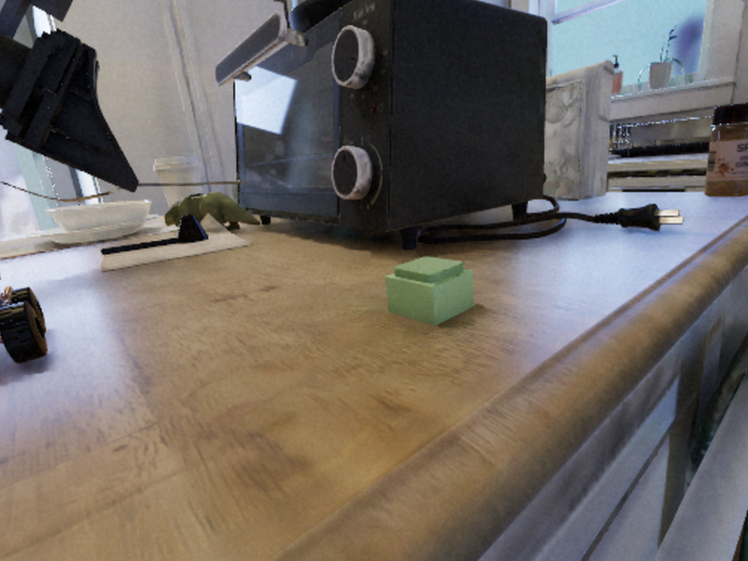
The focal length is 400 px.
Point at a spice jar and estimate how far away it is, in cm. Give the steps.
Pixel: (742, 140)
Endpoints: (726, 197), (740, 104)
Apparent size = √((740 - 726)² + (197 - 104)²) = 94 px
Physical size ≈ 10.3 cm
Depth = focal length × physical size / apparent size = 400 × 10.3 / 94 = 43.8 cm
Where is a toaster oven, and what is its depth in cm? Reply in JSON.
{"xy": [442, 75], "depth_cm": 32.6}
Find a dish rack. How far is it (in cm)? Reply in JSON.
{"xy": [649, 133], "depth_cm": 147.5}
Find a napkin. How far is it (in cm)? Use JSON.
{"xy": [134, 259], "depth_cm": 40.8}
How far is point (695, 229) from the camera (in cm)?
32.7
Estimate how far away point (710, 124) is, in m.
1.340
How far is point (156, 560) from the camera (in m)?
0.083
